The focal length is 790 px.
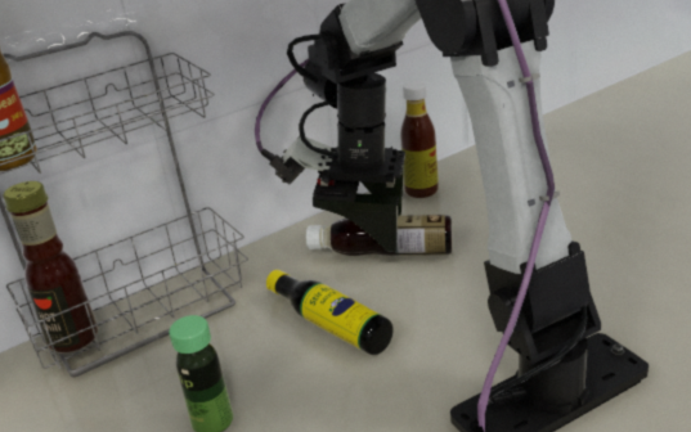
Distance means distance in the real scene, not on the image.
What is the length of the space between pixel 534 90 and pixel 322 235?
1.413 ft

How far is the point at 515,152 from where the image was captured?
0.661 m

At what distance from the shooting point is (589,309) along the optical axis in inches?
28.55

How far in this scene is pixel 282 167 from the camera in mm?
962

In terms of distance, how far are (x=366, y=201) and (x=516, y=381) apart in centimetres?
31.1

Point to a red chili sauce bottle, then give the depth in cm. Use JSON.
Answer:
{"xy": [43, 283], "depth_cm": 84.3}

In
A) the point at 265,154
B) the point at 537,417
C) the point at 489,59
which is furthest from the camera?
the point at 265,154

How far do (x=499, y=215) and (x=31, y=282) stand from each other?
0.503 meters

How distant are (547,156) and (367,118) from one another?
11.48 inches

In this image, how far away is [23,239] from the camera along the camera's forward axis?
2.712 feet

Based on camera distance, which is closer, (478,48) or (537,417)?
(478,48)

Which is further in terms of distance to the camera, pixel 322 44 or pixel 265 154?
pixel 265 154

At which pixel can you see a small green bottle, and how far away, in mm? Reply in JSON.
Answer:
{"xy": [202, 404], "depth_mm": 757}

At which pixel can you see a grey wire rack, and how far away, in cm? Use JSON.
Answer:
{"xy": [102, 361], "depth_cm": 89.2}

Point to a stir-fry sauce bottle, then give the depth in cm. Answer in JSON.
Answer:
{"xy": [372, 334], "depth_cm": 83.9}

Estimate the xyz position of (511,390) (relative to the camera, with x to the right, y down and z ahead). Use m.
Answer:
(0.158, 0.166, 0.748)

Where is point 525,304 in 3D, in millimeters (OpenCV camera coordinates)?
(159, 78, 694)

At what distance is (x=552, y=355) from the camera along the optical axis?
715mm

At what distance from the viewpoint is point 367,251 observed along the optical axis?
101.5 centimetres

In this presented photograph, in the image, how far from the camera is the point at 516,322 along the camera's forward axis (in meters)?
0.698

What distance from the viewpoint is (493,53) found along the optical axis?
2.068ft
